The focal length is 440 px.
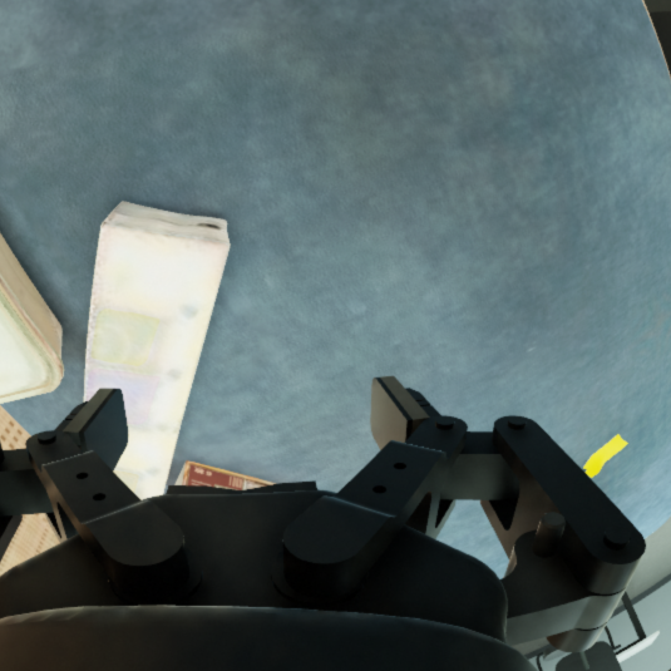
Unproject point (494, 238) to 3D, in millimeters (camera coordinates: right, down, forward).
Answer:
(129, -72, 335)

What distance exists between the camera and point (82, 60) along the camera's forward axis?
0.219 meters

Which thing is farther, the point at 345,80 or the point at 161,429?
the point at 161,429

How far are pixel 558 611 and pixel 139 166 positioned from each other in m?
0.314

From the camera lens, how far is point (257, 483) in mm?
441

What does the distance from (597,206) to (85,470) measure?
40.2 centimetres

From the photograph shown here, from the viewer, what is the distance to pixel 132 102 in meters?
0.242

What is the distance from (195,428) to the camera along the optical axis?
1.310 ft

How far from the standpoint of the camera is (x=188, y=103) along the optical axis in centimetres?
25.0

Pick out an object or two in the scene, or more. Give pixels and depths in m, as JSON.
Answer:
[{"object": "cream container", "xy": [31, 305], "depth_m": 0.286}]

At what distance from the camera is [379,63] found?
0.254 m

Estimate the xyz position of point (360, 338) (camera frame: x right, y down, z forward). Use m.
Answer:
(0.021, 0.002, 0.366)

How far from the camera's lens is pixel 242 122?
0.862ft

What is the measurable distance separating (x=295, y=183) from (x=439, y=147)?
10.7 cm

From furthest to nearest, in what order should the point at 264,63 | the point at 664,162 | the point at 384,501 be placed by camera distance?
the point at 664,162, the point at 264,63, the point at 384,501

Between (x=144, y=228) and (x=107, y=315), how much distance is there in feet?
0.238

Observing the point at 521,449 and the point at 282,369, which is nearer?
the point at 521,449

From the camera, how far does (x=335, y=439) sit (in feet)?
1.400
